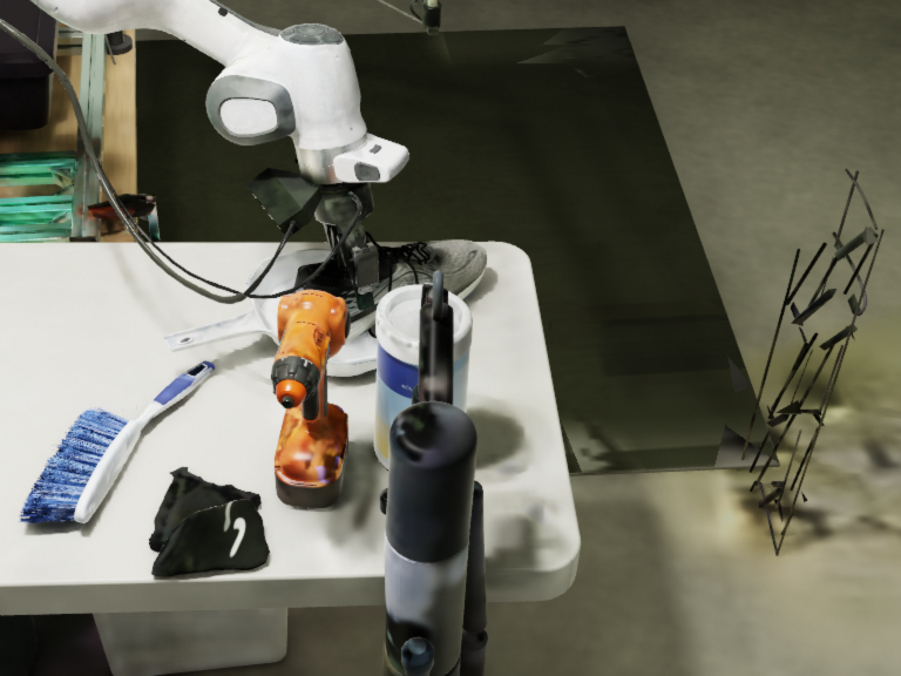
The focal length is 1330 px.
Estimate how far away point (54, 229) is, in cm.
205.9
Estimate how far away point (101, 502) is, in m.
1.516
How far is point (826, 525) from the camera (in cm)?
270.4
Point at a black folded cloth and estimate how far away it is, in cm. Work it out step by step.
Position in the image: (239, 522)
Edge pixels: (166, 540), (264, 533)
Span in the image = √((264 − 166)² + (540 − 533)²) = 98 px
Real span ≈ 10.7 cm
Distance from the camera = focal length × real span ÷ span in the image = 1330 × 10.7 ÷ 98 = 145.2 cm
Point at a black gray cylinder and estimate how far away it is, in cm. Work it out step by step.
Position in the image: (428, 549)
Edge pixels: (388, 474), (474, 473)
Span in the image = √((474 − 388)² + (474 − 473)²) = 86 px
Real span ≈ 8.0 cm
Distance from the camera = focal length × real span ÷ span in the image = 1330 × 8.0 ÷ 86 = 123.7 cm
